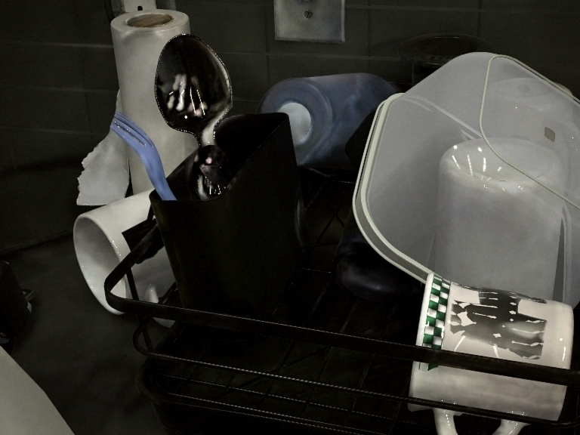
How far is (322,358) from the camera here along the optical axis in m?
0.696

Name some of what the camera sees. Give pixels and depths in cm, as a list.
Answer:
- black dish rack (149, 239): 64.1 cm
- dark utensil (203, 158): 68.5 cm
- large spoon (189, 100): 71.7 cm
- blue plastic fork (155, 171): 61.2 cm

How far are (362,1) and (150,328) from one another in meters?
0.347

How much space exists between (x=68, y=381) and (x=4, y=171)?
1.327ft

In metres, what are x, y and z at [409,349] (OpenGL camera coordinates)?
(0.065, -0.071, -0.518)

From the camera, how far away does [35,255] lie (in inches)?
34.49

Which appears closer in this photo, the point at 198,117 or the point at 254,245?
the point at 254,245

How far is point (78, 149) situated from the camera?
1.014 meters

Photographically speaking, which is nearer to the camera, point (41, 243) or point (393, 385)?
point (393, 385)

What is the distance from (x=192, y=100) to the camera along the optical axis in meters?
0.717

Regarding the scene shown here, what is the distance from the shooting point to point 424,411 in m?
0.636

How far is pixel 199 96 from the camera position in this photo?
2.353 ft

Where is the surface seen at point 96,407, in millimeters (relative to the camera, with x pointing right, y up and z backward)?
(-137, -135, -680)

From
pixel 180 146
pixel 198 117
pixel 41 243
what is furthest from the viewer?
pixel 41 243

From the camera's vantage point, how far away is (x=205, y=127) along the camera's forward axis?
70.5 centimetres

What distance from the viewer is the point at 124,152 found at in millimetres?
874

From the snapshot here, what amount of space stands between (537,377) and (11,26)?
2.221 feet

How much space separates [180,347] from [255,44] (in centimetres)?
34.3
